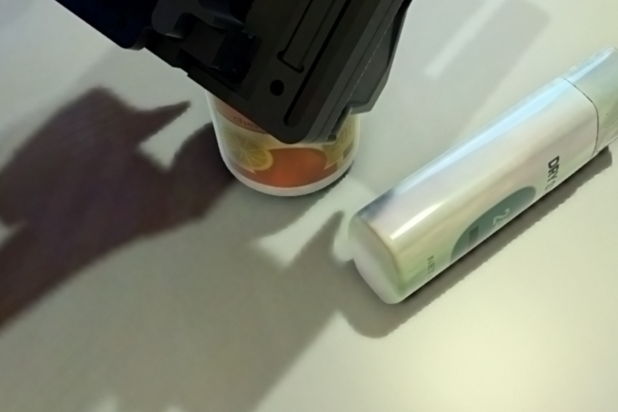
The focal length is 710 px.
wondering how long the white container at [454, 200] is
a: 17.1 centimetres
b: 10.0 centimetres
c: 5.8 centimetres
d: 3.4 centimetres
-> b
